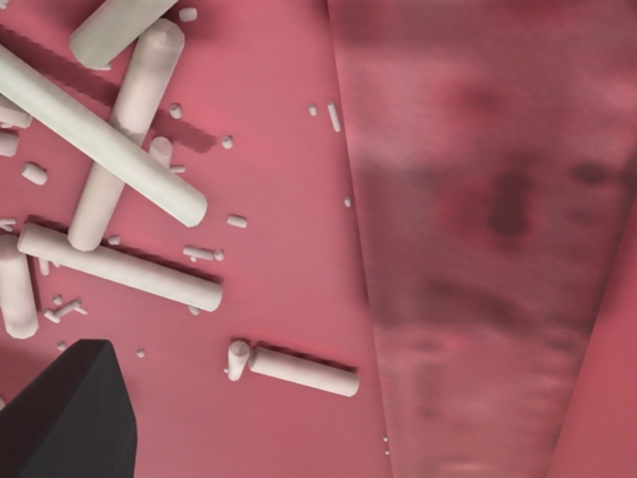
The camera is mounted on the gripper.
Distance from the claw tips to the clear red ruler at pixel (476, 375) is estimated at 0.09 meters.
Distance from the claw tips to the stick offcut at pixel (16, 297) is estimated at 0.09 meters.
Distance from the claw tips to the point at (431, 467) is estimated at 0.14 meters.
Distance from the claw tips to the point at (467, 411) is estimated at 0.11 meters.
